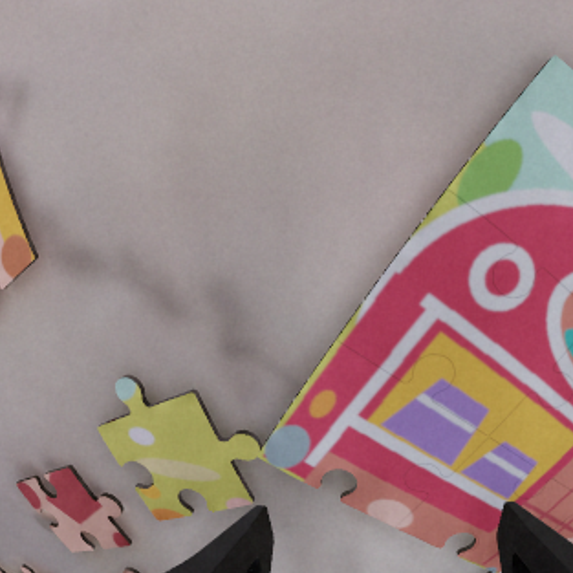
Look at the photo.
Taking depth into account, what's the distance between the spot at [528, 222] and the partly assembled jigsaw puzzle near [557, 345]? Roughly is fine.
0.03m
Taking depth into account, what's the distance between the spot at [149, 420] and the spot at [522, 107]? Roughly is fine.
0.14m
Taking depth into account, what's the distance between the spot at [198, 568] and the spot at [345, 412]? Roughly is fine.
0.06m
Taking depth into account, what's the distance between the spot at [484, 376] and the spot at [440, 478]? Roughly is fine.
0.04m
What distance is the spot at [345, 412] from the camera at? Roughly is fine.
0.11m
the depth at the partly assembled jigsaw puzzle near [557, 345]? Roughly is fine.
0.09m
